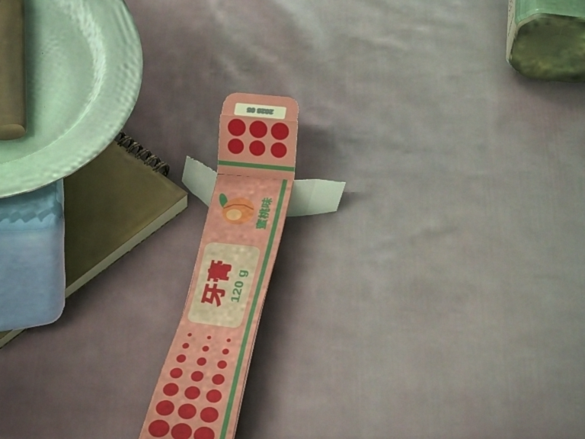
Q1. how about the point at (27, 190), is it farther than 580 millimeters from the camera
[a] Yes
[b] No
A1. [a] Yes

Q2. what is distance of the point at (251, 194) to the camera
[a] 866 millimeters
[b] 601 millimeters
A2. [a] 866 millimeters

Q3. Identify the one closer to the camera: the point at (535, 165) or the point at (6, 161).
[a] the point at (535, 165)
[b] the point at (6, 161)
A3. [b] the point at (6, 161)

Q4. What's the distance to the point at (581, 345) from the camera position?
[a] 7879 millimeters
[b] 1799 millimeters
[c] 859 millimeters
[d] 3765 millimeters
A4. [c] 859 millimeters

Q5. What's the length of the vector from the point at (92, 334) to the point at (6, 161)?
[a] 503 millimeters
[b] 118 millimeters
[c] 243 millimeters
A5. [b] 118 millimeters

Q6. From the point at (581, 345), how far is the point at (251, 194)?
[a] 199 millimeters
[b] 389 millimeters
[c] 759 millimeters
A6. [a] 199 millimeters

